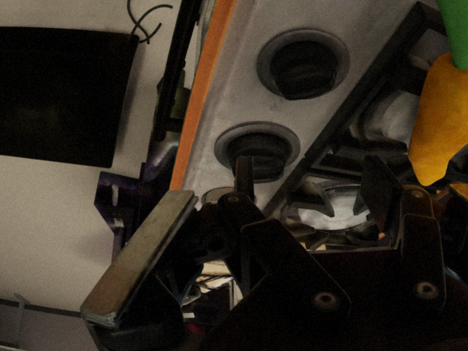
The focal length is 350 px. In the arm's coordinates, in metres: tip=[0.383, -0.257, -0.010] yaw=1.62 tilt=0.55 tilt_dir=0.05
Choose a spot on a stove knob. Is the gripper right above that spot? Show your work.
Stove knob: at (317, 61)
Spot straight below the gripper: (297, 93)
Offset right in the image ~ 0.007 m
Offset up in the image ~ 0.033 m
Image right, in the arm's axes = (cos(yaw), sin(yaw)) = (cos(1.62), sin(1.62)) = (-0.049, 0.999)
Image up, in the arm's axes = (-sin(yaw), cos(yaw)) = (-0.999, -0.049)
Move = offset right * image right + offset up * image up = 0.007 * (-0.049, 0.999) + 0.033 * (-0.999, -0.049) = (-0.033, 0.005) m
Target = tip + move = (0.383, -0.257) + (-0.033, 0.005) = (0.350, -0.252) m
Length of the move = sqrt((-0.033)**2 + 0.005**2) = 0.033 m
Lined up (within 0.02 m)? 0.033 >= 0.02, so no
